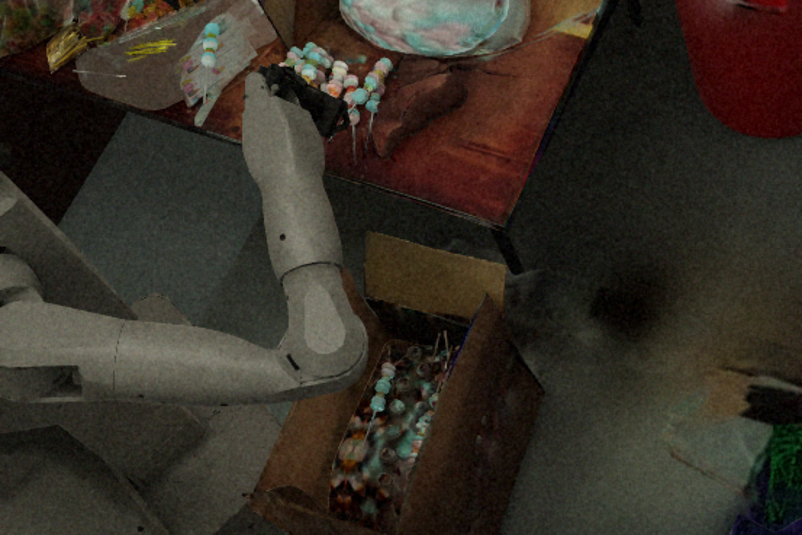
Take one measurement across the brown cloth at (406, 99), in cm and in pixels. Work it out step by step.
Real size ~ 16.4 cm
Edges: (372, 124), (451, 68)
Apparent size = sqrt((451 - 372)**2 + (124 - 68)**2) = 97 px
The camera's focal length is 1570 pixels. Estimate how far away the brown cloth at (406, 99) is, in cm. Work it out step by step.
Distance = focal length * real size / apparent size = 1570 * 16.4 / 97 = 265.4 cm
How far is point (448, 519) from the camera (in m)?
2.692
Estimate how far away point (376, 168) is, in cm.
266.6
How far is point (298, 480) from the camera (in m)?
2.800
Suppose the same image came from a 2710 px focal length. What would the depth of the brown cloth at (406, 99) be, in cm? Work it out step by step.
Distance = focal length * real size / apparent size = 2710 * 16.4 / 97 = 458.2 cm
